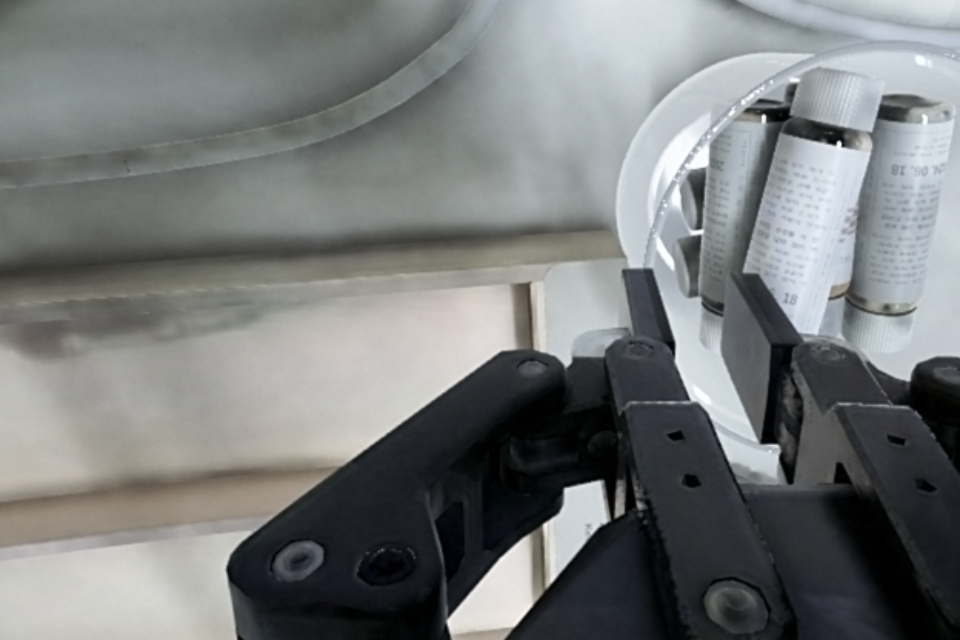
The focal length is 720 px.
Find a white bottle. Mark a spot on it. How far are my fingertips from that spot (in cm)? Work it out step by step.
Where the fingertips would meet: pixel (686, 308), depth ~ 16.9 cm
White bottle: pixel (790, 220), depth ~ 18.8 cm
Forward = object depth - fingertip depth = 18.8 - 16.9 = 1.9 cm
Right of the fingertips ~ 3.1 cm
Down from the fingertips ~ -2.1 cm
Straight-line distance = sqrt(forward**2 + right**2 + down**2) = sqrt(1.9**2 + 3.1**2 + (-2.1)**2) = 4.2 cm
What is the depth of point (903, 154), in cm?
20.0
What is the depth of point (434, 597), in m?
0.076
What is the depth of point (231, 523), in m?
0.242
